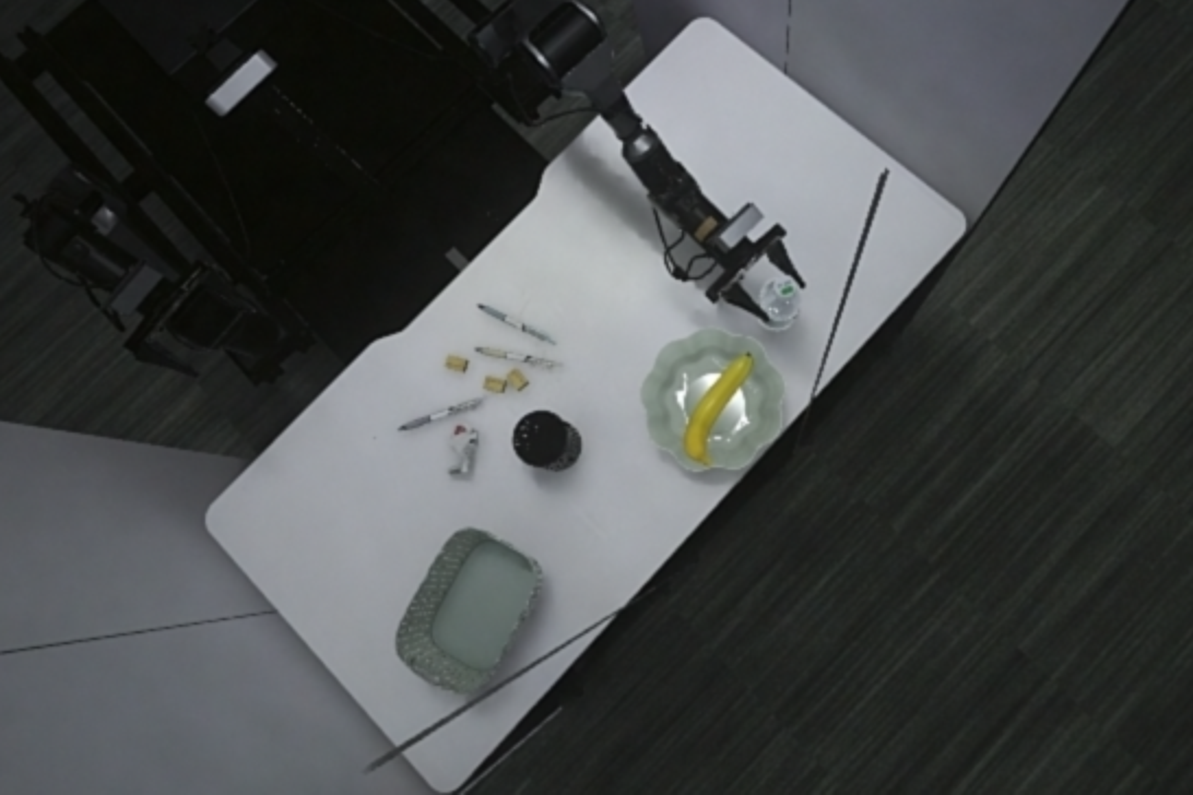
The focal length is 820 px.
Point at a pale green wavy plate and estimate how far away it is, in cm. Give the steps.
Location: (730, 448)
Opposite edges: (662, 449), (764, 347)
Size in the image = sqrt((764 - 662)^2 + (449 - 347)^2) = 144 px
True size: about 21.8 cm
Depth = focal length * true size / size in the image = 820 * 21.8 / 144 = 124.1 cm
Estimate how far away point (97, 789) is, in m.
0.780
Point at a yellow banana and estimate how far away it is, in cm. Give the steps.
Location: (730, 378)
Opposite edges: (692, 460), (734, 360)
Size in the image = sqrt((734 - 692)^2 + (460 - 360)^2) = 108 px
True size: about 16.4 cm
Depth = focal length * true size / size in the image = 820 * 16.4 / 108 = 124.5 cm
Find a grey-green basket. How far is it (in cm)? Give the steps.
Location: (464, 608)
Opposite edges: (419, 585), (515, 638)
Size in the image = sqrt((515 - 419)^2 + (638 - 585)^2) = 110 px
True size: about 16.0 cm
Depth = focal length * true size / size in the image = 820 * 16.0 / 110 = 119.3 cm
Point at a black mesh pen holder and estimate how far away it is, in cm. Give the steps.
Location: (560, 446)
Opposite edges: (515, 426), (578, 458)
Size in the image = sqrt((578 - 515)^2 + (458 - 426)^2) = 71 px
True size: about 11.3 cm
Depth = focal length * true size / size in the image = 820 * 11.3 / 71 = 130.5 cm
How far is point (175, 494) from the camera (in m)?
1.361
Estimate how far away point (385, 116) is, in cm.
144.7
